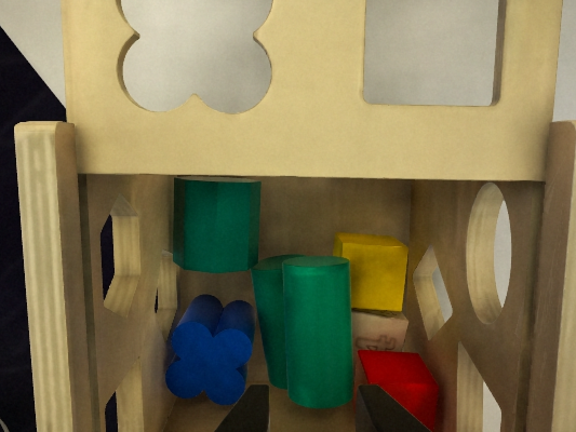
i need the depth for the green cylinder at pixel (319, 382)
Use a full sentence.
The green cylinder at pixel (319, 382) appears at a camera distance of 0.192 m.
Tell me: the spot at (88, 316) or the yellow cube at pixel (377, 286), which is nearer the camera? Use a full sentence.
Of the spot at (88, 316) and the yellow cube at pixel (377, 286), the shallower in depth is the spot at (88, 316).
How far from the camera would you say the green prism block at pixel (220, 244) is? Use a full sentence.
The estimated depth of the green prism block at pixel (220, 244) from the camera is 0.201 m.
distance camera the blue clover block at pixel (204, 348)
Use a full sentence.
The distance from the camera to the blue clover block at pixel (204, 348) comes out to 0.205 m.
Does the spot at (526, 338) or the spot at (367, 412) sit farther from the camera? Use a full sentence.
Between the spot at (367, 412) and the spot at (526, 338), the one that lies farther from the camera is the spot at (526, 338).
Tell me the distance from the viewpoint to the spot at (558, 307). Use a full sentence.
In this image, the depth of the spot at (558, 307) is roughly 0.114 m.
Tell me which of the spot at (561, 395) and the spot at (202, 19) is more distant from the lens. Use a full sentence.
Seen from the camera, of the spot at (561, 395) and the spot at (202, 19) the further one is the spot at (202, 19).
